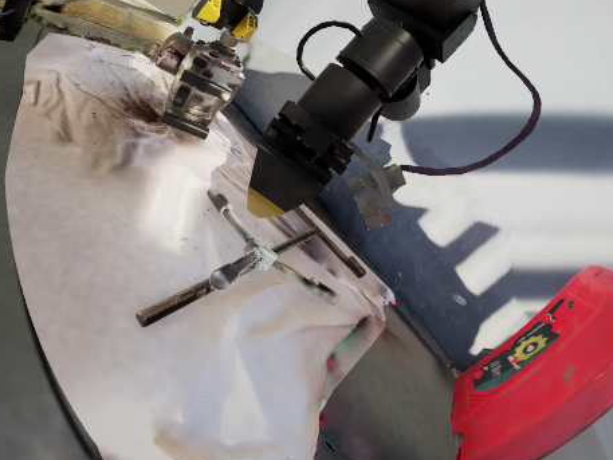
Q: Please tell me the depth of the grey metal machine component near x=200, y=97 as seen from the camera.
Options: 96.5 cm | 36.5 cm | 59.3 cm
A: 36.5 cm
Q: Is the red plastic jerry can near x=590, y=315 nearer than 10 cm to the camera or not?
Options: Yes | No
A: No
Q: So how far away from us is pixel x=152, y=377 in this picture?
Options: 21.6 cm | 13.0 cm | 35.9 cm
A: 13.0 cm
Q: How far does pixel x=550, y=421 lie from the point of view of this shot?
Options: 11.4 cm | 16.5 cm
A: 16.5 cm
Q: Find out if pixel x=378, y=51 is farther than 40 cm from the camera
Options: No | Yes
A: No
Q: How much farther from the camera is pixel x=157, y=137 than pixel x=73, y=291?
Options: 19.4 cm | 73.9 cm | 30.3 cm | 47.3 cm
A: 19.4 cm
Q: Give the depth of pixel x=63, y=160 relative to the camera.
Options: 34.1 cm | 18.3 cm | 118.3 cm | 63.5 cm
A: 18.3 cm
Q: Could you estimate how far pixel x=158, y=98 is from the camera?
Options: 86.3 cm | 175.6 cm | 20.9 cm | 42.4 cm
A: 42.4 cm
